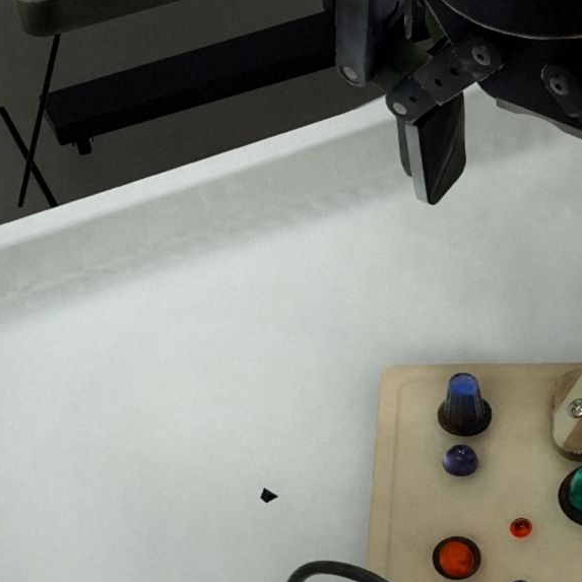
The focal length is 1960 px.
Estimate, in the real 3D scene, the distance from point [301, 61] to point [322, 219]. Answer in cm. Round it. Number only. 110
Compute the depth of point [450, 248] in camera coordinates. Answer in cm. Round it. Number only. 72
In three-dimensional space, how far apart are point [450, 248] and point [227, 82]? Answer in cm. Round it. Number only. 112
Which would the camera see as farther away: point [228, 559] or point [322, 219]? point [322, 219]
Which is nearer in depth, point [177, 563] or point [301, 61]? point [177, 563]
